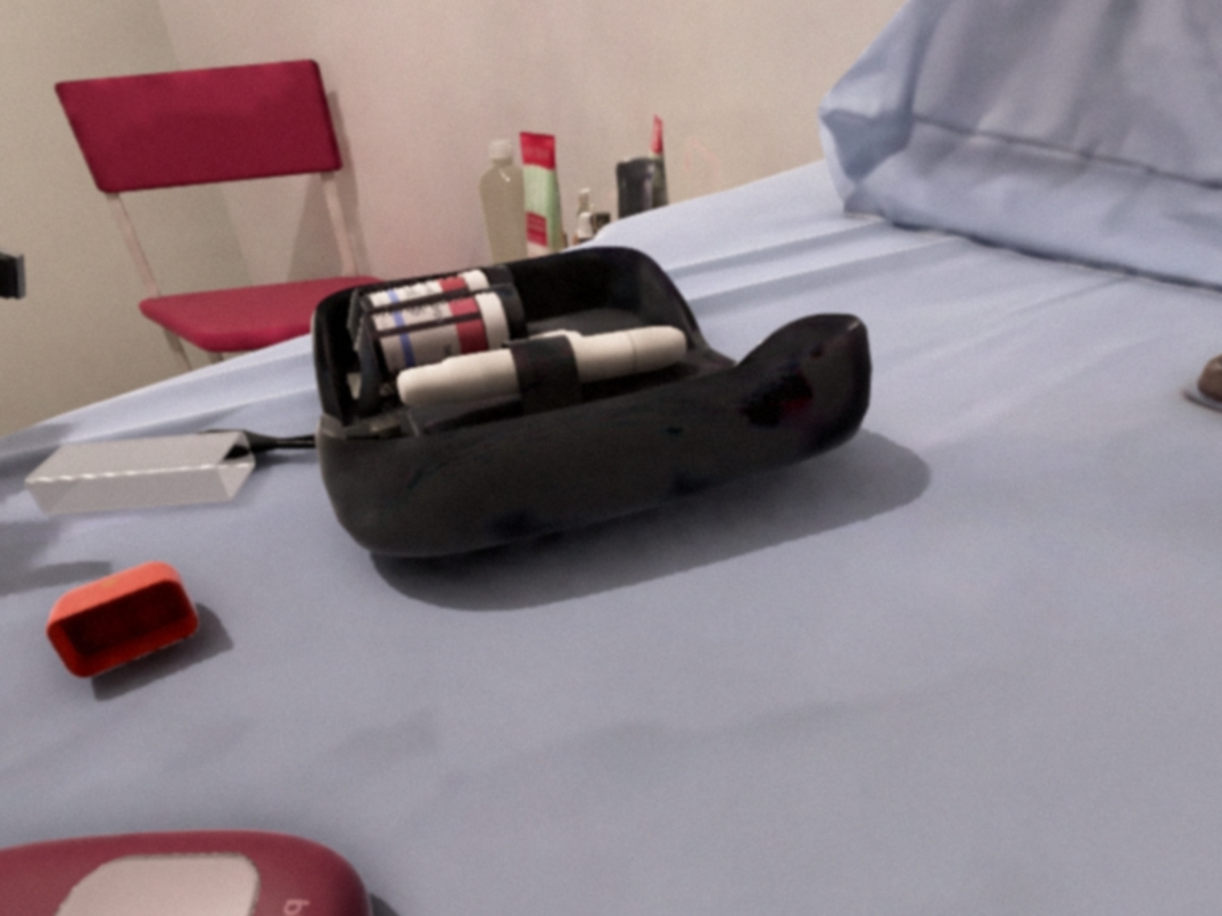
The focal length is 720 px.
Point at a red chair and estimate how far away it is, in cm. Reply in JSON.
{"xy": [205, 136], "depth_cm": 142.6}
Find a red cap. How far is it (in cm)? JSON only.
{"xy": [142, 604], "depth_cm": 17.4}
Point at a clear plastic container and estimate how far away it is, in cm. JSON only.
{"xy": [108, 478], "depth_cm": 22.0}
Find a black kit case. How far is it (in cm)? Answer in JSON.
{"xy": [459, 499], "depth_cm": 16.5}
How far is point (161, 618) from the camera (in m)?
0.177
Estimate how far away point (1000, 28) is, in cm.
35.9
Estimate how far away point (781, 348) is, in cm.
23.5
